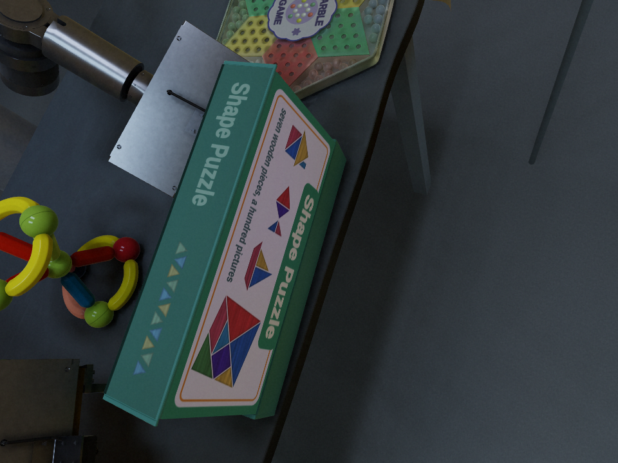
In this picture, how far from the camera is the straight stick at (78, 295) (m)? -> Approximately 0.536 m
Compare the green puzzle box at (244, 240) with the yellow curved stick at (42, 258): which one is closer to the camera? -> The green puzzle box
Depth of the surface at (549, 212) from the viewer (m)? -> Approximately 1.150 m
Determine whether the surface at (444, 187) is located at a distance greater than 3 m from the camera. Answer yes or no. -> No
Distance from camera to the surface at (8, 384): does it exceed 0.8 m? Answer yes or no. -> No
